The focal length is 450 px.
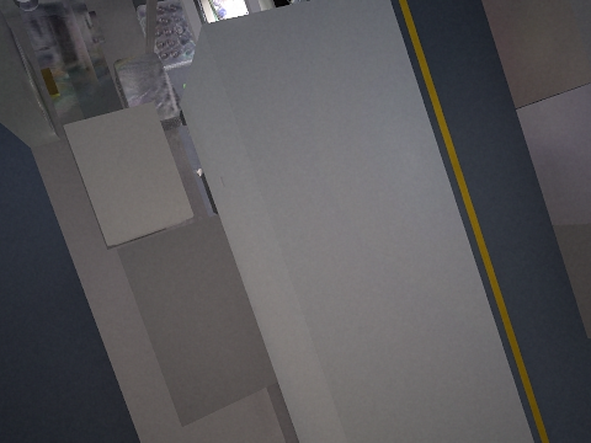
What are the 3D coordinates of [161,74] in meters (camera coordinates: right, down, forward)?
(-0.657, -0.724, 2.162)

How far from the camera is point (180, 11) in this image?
2357 millimetres

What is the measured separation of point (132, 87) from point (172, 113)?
0.731ft

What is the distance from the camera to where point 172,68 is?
7.888 feet

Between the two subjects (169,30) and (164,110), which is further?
(169,30)

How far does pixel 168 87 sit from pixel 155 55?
0.165 metres

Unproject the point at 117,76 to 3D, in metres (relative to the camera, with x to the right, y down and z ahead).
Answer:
(-0.856, -0.697, 2.105)

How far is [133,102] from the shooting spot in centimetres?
211.2

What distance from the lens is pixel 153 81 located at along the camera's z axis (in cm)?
214.7

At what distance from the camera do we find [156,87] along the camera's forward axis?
7.058 ft

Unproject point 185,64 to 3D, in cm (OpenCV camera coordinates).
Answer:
(-60.2, -85.9, 241.0)

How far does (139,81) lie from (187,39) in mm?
419

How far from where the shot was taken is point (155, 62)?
2155 millimetres

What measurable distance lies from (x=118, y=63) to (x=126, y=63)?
0.111 feet

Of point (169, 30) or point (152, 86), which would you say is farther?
point (169, 30)

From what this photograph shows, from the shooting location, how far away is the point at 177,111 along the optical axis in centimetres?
218.0

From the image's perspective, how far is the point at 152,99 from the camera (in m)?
2.141

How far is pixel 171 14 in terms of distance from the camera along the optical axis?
234.2cm

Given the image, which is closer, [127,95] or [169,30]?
[127,95]

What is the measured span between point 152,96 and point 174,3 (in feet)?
1.955

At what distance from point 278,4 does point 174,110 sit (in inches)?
46.84
